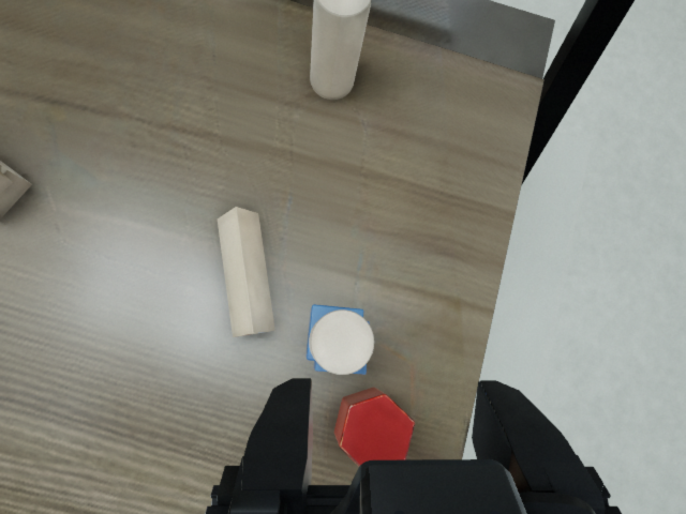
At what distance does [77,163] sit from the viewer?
321 millimetres

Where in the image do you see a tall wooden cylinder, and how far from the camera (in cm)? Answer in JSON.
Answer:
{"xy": [344, 38], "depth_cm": 27.2}

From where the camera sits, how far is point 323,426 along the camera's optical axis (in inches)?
12.17

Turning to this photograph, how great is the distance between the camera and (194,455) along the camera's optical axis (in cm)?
30.0

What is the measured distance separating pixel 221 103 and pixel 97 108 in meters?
0.08

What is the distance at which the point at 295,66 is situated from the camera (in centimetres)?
34.5

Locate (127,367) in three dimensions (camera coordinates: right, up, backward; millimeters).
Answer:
(-129, -66, -305)

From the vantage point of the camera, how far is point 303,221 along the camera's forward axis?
0.33 m

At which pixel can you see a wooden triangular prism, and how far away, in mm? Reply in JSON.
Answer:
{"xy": [243, 284], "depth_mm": 298}

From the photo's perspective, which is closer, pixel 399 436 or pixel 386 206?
pixel 399 436

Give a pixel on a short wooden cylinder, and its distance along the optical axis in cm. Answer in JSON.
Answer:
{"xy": [343, 351], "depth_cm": 22.9}

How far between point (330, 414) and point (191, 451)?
0.08m

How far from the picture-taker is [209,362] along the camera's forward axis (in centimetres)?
30.9

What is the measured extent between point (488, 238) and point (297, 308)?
0.13 metres

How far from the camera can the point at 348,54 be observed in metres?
0.29

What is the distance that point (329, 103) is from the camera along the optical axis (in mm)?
343

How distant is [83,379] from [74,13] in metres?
0.24

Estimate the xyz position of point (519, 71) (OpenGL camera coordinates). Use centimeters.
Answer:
(12.5, 13.2, -36.2)

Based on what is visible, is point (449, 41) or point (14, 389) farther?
point (449, 41)
